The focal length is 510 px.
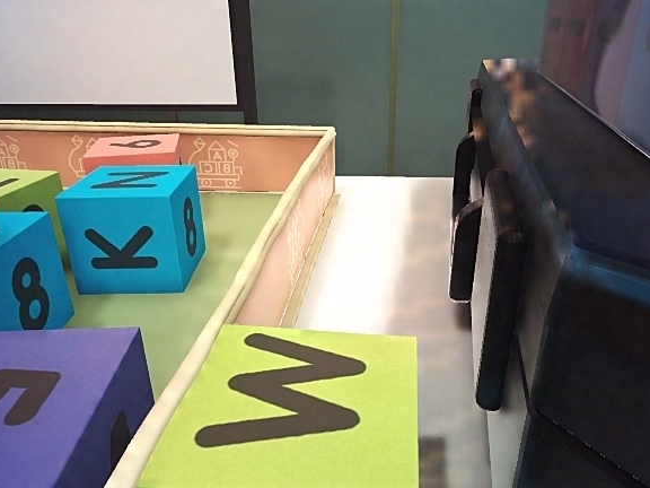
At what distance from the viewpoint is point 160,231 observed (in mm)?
229

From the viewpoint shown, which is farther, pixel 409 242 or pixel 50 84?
pixel 50 84

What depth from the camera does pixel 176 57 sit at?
3.925 ft

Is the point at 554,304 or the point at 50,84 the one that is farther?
the point at 50,84

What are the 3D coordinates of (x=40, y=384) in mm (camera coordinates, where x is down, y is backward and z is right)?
(30, -110, -60)

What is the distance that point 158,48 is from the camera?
3.910ft

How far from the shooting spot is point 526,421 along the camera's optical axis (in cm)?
9.1

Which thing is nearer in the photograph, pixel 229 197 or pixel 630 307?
pixel 630 307

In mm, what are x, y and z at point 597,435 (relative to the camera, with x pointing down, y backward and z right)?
(29, -78, 42)

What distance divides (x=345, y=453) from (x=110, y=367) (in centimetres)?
5.7

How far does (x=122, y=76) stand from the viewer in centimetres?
122.6

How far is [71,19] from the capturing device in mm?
1185

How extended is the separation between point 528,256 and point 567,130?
0.212 ft

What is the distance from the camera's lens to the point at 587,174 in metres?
0.11

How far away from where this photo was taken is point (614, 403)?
0.243 ft

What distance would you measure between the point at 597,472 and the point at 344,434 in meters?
0.04

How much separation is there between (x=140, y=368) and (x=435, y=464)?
0.287 feet
